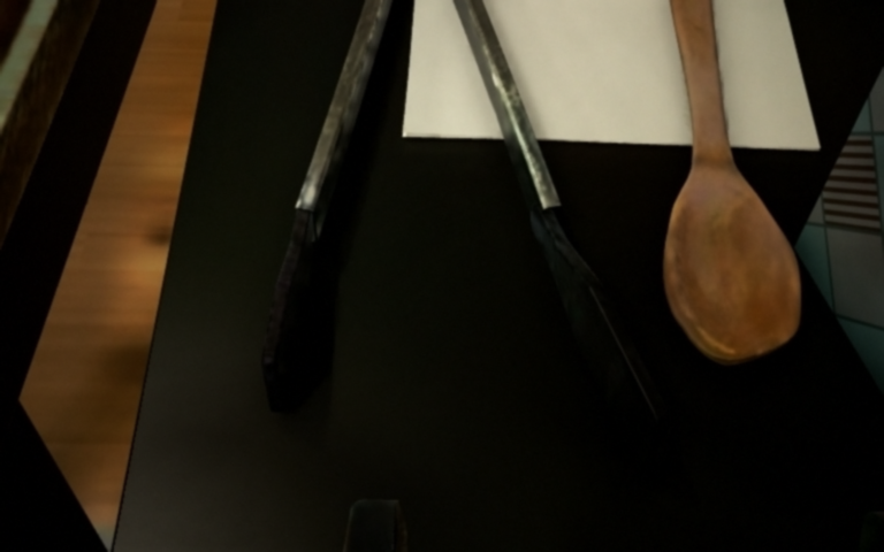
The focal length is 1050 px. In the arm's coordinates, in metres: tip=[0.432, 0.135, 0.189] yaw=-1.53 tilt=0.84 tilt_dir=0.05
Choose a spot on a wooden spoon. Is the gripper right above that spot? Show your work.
Wooden spoon: at (730, 246)
Where the gripper would land: below the image
Gap right in the image ≈ 0.079 m
Gap up in the image ≈ 0.172 m
Image right, in the arm's axes = (cos(yaw), sin(yaw)) = (cos(-1.53), sin(-1.53)) = (0.041, -0.999)
Image up, in the arm's axes = (-sin(yaw), cos(yaw)) = (0.999, 0.041)
Move = gap right * image right + gap up * image up = 0.079 * (0.041, -0.999) + 0.172 * (0.999, 0.041) = (0.175, -0.072) m
Goal = tip + move = (0.432, 0.135) + (0.175, -0.072) = (0.607, 0.063) m
Distance to move = sqrt(0.175^2 + (-0.072)^2) = 0.189 m
Lined up (within 0.02 m)? 0.189 >= 0.02, so no
